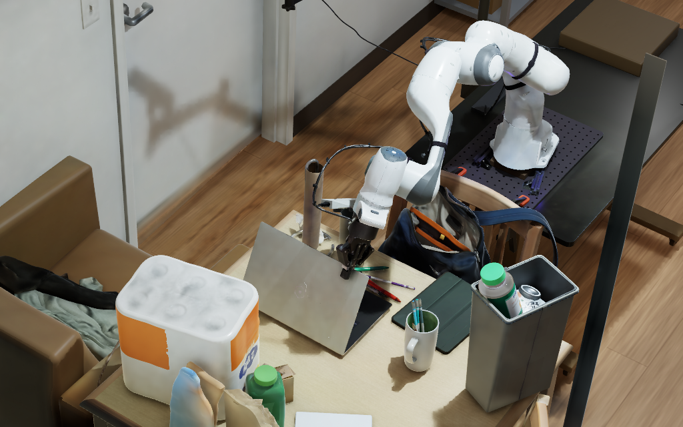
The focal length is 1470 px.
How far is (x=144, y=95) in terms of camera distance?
4915 millimetres

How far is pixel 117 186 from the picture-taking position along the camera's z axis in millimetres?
4824

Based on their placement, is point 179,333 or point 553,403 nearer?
point 179,333

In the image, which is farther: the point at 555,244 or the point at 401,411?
the point at 555,244

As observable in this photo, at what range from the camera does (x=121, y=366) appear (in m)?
3.772

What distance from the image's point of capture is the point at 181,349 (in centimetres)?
350.7

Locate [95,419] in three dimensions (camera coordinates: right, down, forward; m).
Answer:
(-0.621, 0.522, 3.725)

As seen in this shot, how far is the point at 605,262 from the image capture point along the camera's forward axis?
243.8cm

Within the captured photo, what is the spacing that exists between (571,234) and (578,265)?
1.089 meters

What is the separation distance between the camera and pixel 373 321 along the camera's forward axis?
153.73 inches

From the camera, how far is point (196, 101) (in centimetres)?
521.3

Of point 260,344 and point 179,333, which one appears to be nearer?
point 179,333

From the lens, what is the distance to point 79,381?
12.616ft

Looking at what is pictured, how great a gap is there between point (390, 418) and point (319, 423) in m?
0.181

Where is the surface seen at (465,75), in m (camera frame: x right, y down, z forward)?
(0.326, -0.362, 3.859)

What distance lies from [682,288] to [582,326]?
1.415ft

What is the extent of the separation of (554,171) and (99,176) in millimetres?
1444
